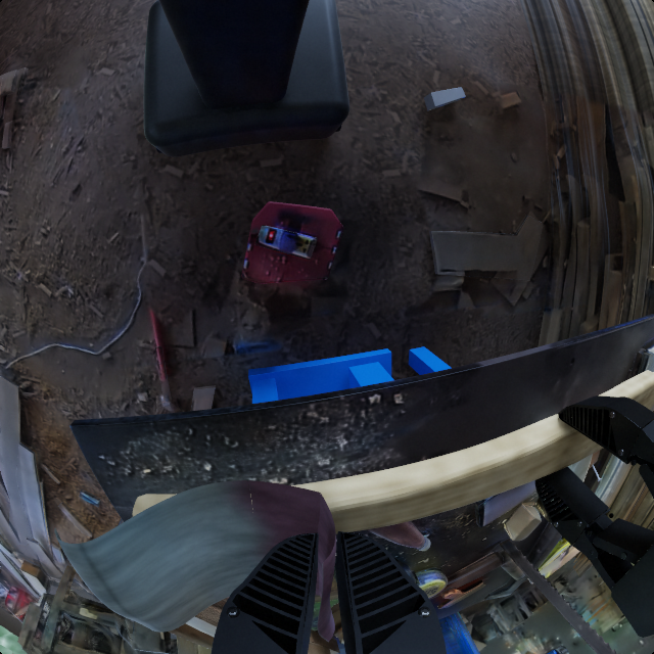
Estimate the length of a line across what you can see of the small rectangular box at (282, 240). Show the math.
Actual size ≈ 12.8 cm
Opposite edges: (258, 235), (313, 248)
Size in pixels = √((313 - 258)² + (248 - 235)²) = 57 px
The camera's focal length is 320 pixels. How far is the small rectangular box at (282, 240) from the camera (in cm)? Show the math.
Depth = focal length · actual size / size in pixels = 320 · 12.8 / 57 = 71.9 cm
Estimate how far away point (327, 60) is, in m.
0.536
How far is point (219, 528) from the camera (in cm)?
11.4
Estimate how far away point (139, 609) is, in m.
0.081
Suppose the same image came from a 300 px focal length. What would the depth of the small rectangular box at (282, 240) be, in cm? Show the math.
Depth = focal length · actual size / size in pixels = 300 · 12.8 / 57 = 67.4 cm
